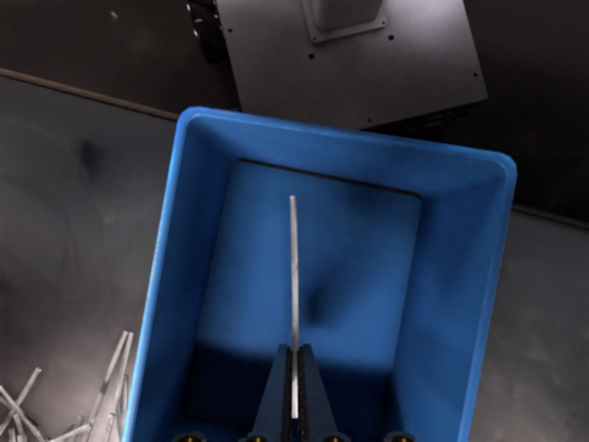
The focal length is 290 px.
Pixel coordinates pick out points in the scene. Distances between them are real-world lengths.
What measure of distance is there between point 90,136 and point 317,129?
0.536 feet

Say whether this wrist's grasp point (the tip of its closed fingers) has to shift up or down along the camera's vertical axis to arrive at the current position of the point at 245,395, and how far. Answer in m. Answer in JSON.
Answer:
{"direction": "down", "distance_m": 0.031}

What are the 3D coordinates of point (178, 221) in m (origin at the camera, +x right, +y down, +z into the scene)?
(-0.053, 0.000, 0.131)

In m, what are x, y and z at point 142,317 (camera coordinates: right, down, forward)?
(-0.100, 0.063, 0.190)

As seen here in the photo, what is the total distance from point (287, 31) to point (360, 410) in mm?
734

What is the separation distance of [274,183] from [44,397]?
0.669 feet

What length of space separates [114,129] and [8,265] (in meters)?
0.113

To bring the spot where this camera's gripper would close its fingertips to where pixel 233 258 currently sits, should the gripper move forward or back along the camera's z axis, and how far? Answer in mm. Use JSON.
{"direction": "forward", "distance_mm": 32}

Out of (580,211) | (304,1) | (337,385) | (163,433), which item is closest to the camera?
(163,433)

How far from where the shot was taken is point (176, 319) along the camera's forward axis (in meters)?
0.148

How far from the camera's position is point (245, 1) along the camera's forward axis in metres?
0.663

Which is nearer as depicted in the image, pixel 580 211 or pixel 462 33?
pixel 462 33

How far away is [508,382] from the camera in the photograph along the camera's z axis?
189 millimetres

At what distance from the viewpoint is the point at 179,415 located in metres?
0.177

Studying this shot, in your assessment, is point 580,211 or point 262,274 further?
point 580,211

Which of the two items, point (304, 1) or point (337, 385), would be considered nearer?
point (337, 385)

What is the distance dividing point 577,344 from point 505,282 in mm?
62

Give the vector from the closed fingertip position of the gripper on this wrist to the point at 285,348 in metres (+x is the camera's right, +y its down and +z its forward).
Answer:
(-0.005, -0.011, -0.003)

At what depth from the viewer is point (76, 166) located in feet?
0.632

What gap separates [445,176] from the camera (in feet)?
0.496

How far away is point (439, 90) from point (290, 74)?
1.117 ft

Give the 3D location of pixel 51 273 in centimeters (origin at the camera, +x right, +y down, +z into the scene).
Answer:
(-16.0, 3.5, 19.0)

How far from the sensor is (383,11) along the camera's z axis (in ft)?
2.137

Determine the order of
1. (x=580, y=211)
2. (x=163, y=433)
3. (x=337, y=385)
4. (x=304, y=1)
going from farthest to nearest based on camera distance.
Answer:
(x=580, y=211)
(x=304, y=1)
(x=337, y=385)
(x=163, y=433)

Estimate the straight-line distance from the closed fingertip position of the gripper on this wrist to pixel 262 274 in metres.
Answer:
0.058

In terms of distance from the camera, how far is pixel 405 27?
2.174 feet

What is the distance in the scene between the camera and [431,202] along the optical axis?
0.591ft
